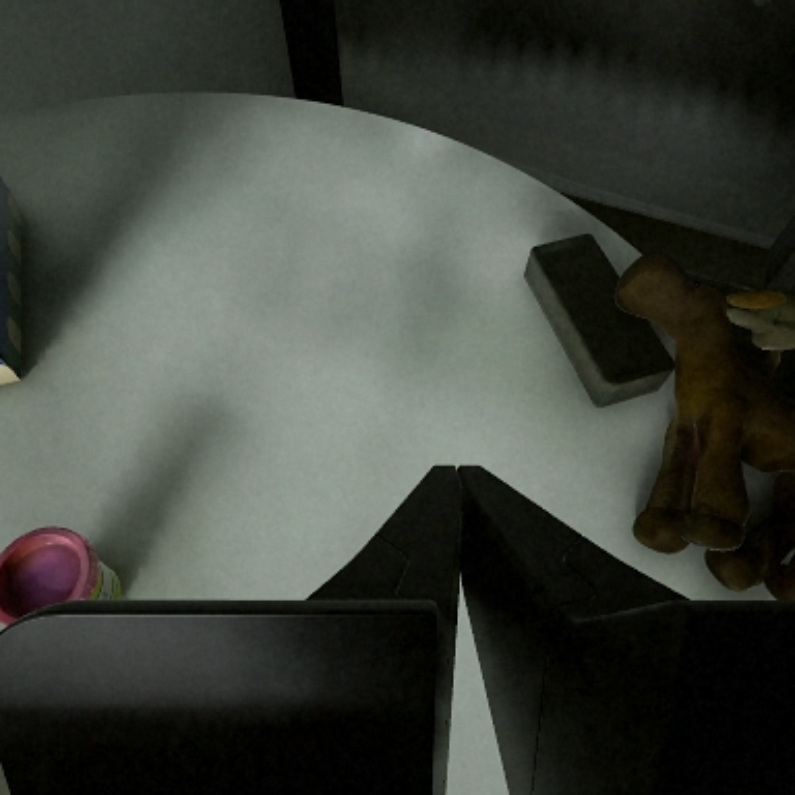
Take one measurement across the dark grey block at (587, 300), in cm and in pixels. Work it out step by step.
True size ≈ 12.8 cm
Edges: (555, 241), (640, 395)
Size in the image = √((640 − 555)² + (395 − 241)²) = 176 px
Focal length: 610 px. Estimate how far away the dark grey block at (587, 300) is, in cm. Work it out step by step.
Distance from the camera = focal length × true size / size in the image = 610 × 12.8 / 176 = 44.4 cm
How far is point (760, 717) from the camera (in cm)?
3.9
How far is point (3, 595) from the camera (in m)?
0.301
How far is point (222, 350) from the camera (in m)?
0.432
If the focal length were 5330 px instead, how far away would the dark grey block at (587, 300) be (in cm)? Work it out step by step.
Distance from the camera = focal length × true size / size in the image = 5330 × 12.8 / 176 = 387.6 cm
